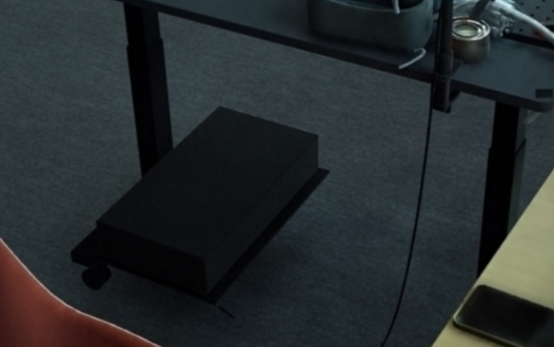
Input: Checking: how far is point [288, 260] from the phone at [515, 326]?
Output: approx. 1.23 m
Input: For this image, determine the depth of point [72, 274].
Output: approx. 2.51 m
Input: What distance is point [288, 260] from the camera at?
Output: approx. 2.51 m
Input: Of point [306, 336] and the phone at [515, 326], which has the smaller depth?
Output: the phone at [515, 326]
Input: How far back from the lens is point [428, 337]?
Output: approx. 2.31 m
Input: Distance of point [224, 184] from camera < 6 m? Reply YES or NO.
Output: YES
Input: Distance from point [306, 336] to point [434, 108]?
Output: approx. 0.77 m
